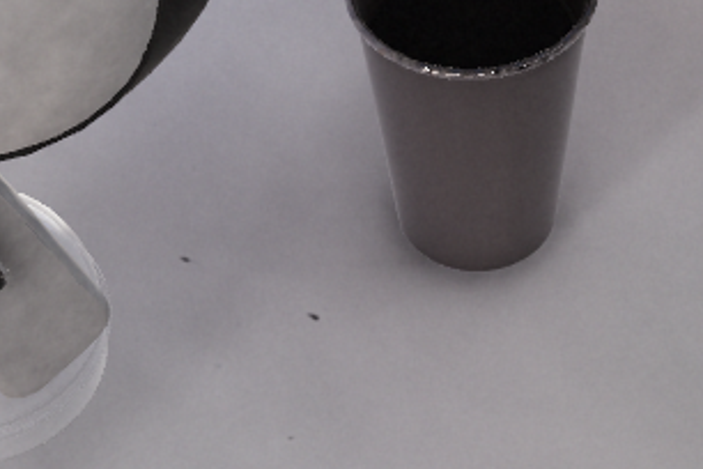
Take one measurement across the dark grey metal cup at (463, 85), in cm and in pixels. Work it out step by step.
Physical span ≈ 7.7 cm
Endpoints: (374, 108), (580, 57)
Apparent span = √((580 - 374)² + (108 - 57)²) = 212 px
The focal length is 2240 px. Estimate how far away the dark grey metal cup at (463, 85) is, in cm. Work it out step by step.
Depth = focal length × physical span / apparent span = 2240 × 7.7 / 212 = 81.4 cm
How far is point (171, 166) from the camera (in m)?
0.90
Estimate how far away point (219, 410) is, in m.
0.81
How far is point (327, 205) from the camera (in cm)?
87.8
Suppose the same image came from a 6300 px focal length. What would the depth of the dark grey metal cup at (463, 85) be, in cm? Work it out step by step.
Depth = focal length × physical span / apparent span = 6300 × 7.7 / 212 = 228.8 cm
